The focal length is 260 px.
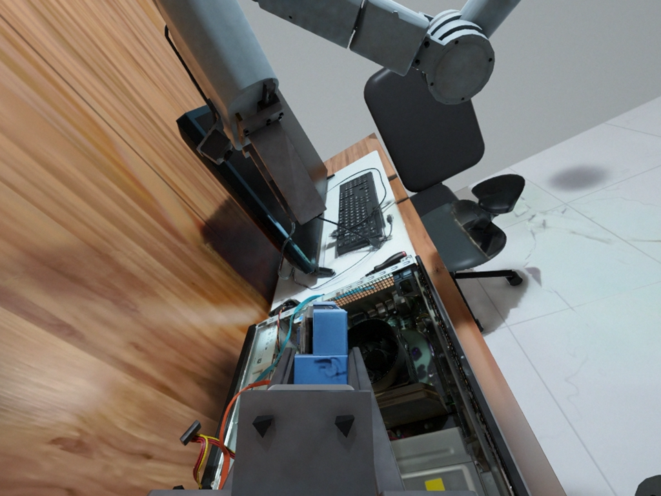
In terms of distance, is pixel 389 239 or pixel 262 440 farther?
pixel 389 239

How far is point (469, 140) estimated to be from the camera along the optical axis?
1229 millimetres

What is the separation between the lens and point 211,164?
0.519m

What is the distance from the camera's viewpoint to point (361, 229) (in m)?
0.744

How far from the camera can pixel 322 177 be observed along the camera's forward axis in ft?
3.627

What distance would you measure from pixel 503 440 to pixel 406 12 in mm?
393

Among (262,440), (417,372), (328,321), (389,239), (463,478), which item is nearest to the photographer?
(262,440)

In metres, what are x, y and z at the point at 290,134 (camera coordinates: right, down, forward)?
(-0.146, -0.412, 0.952)

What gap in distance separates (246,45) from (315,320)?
18.5 centimetres

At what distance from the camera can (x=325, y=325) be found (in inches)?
6.01

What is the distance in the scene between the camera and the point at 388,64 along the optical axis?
0.277 meters

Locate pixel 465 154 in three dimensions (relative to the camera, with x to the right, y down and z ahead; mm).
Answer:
(644, -447, 1260)

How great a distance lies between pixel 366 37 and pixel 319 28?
0.048m

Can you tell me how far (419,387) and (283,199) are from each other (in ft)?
0.896

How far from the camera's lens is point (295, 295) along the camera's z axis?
2.328 feet

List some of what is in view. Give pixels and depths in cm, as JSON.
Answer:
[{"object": "light blue data cable", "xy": [259, 377], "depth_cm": 42.3}, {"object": "orange data cable", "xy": [226, 466], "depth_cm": 31.9}, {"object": "black power connector", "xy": [186, 439], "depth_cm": 30.6}]

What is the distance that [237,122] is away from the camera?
21.8 cm

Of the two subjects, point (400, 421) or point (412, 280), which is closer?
point (400, 421)
